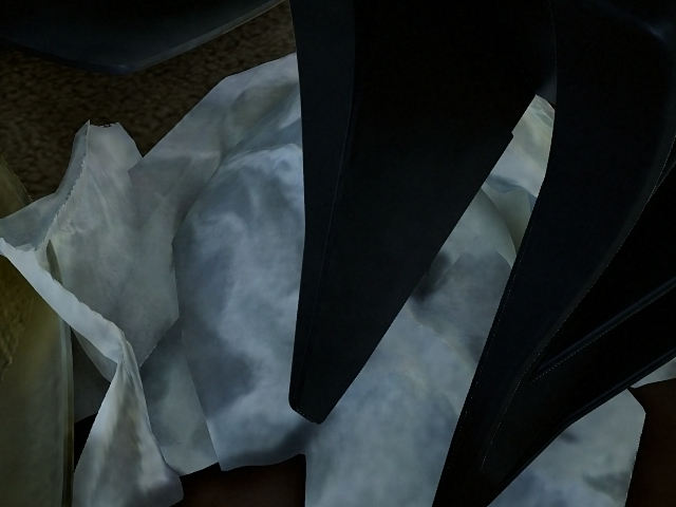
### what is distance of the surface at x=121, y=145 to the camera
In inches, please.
The camera is separated from the surface at x=121, y=145 by 16.9 in.

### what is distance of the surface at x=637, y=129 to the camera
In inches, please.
The camera is separated from the surface at x=637, y=129 by 9.0 in.

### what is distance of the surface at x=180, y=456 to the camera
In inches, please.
The camera is separated from the surface at x=180, y=456 by 14.1 in.

